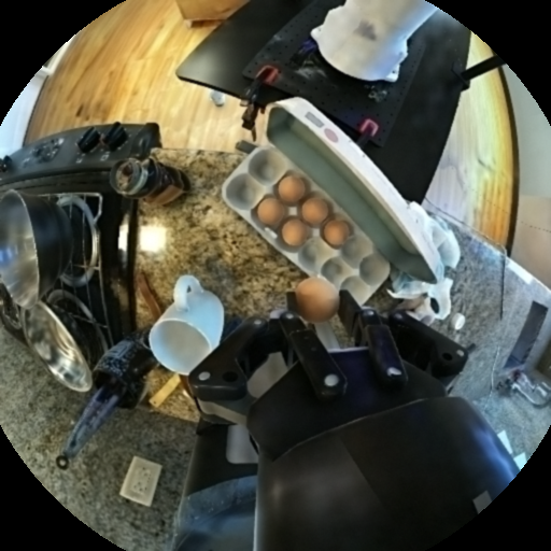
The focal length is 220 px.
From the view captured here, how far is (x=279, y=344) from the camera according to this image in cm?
11.9

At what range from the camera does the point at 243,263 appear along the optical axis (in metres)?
0.34

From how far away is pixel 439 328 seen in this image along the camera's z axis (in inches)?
16.19

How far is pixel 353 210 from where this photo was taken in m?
0.29

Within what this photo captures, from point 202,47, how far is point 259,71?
165mm

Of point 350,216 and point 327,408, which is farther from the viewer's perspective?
point 350,216

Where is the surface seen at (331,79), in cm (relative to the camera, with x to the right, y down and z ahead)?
(10.9, -37.7, 28.3)

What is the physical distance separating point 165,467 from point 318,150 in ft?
2.16

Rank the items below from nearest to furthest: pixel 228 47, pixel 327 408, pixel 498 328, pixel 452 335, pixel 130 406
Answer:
pixel 327 408
pixel 130 406
pixel 228 47
pixel 452 335
pixel 498 328

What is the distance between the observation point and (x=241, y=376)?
0.250 ft

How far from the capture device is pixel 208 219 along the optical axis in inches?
12.55

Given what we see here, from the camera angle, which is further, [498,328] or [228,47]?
[498,328]

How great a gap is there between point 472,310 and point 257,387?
23.17 inches

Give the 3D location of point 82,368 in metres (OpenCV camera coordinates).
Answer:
(-0.461, 0.222, 0.334)

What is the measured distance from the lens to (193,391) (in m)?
0.07

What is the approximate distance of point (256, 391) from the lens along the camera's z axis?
0.23 meters

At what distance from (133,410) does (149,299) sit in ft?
1.16
